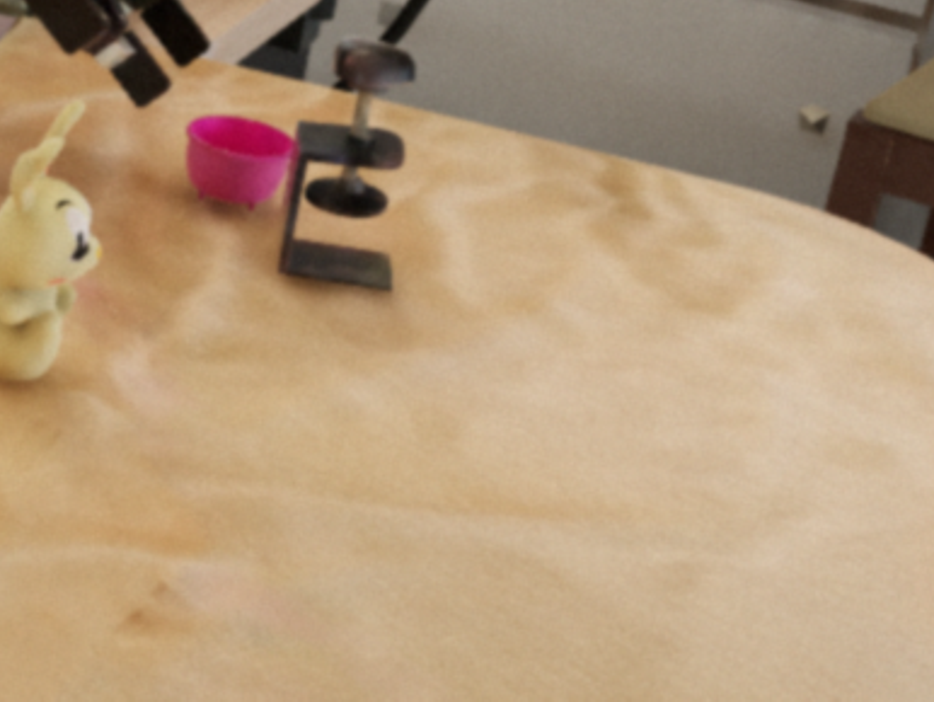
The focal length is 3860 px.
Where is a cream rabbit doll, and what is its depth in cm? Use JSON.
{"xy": [30, 289], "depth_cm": 179.2}
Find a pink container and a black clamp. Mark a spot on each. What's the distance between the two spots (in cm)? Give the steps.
Pink container: at (228, 153), depth ≈ 206.1 cm
Black clamp: at (364, 59), depth ≈ 197.9 cm
Offset across the image ≈ 9.2 cm
Depth offset = 206.1 − 197.9 = 8.2 cm
Straight-line distance = √(offset across the image² + depth offset²) = √(9.2² + 8.2²) = 12.3 cm
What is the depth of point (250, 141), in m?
2.118
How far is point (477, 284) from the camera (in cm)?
206.4
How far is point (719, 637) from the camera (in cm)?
173.4
